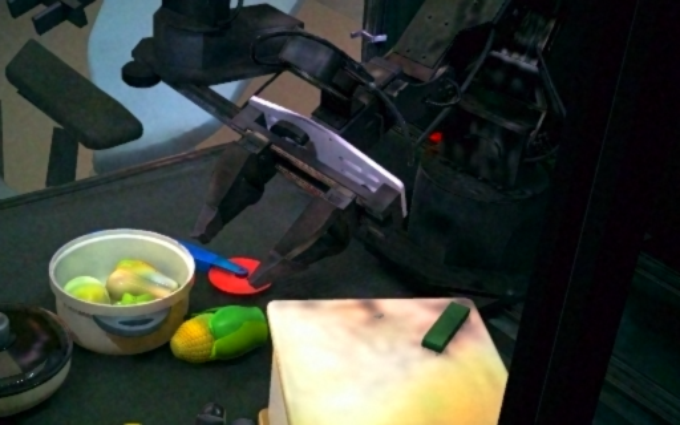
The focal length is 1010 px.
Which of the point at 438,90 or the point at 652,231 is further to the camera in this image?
the point at 652,231

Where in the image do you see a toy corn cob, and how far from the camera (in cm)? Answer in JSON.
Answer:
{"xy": [247, 323], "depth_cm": 81.9}

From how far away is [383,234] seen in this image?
726 millimetres

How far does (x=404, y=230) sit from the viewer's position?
0.992m

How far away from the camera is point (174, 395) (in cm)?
78.5

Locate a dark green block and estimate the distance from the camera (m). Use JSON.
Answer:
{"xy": [442, 338], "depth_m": 0.681}

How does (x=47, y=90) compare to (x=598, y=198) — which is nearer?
(x=598, y=198)

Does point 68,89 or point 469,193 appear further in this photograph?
point 68,89

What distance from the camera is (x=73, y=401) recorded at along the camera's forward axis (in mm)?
767

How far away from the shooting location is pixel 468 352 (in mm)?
683

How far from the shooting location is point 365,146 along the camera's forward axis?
0.768 m

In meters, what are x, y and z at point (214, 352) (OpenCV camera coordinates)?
(-0.099, 0.111, 0.797)

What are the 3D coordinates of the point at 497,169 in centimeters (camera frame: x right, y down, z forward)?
(14.5, -4.0, 92.9)

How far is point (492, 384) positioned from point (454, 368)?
0.027 m

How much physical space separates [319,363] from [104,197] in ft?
1.517

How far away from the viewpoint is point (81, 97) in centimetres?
143.6

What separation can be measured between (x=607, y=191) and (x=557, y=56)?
2.824 ft

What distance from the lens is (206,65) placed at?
129.9 centimetres

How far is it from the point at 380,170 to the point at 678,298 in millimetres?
412
